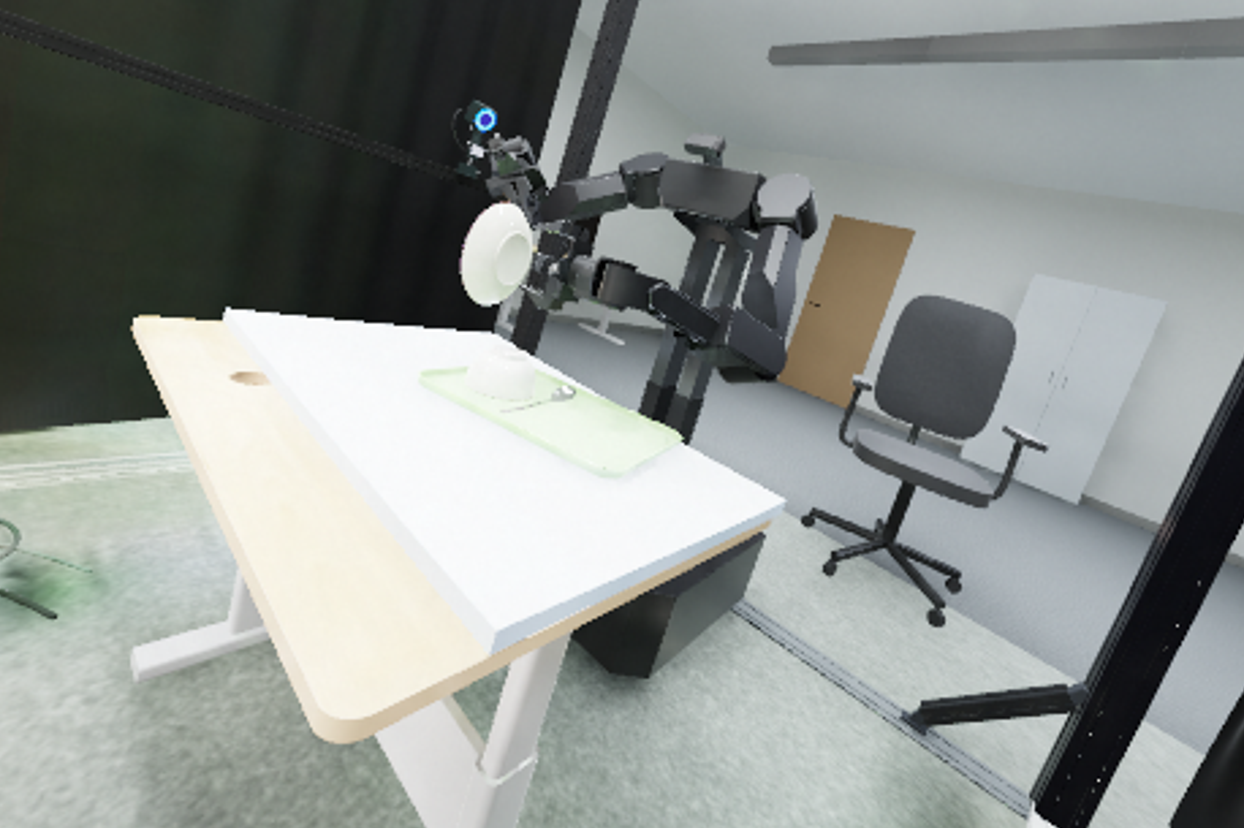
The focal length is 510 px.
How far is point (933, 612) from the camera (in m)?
1.793
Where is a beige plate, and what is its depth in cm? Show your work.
Pixel: (482, 275)
Edge pixels: (497, 203), (497, 300)
Span in the image = 300 - 203 = 97 px
Physical span: about 16.5 cm
Distance = focal length * physical span / span in the image = 510 * 16.5 / 97 = 86.8 cm
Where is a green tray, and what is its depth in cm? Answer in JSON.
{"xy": [623, 435], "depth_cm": 82.4}
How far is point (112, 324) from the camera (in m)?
1.418
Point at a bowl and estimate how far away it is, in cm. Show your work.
Pixel: (495, 367)
Edge pixels: (467, 373), (534, 373)
Span in the image = 534 - 467 = 67 px
Physical span: about 10.3 cm
Distance = focal length * physical span / span in the image = 510 * 10.3 / 67 = 78.4 cm
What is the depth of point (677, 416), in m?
1.348
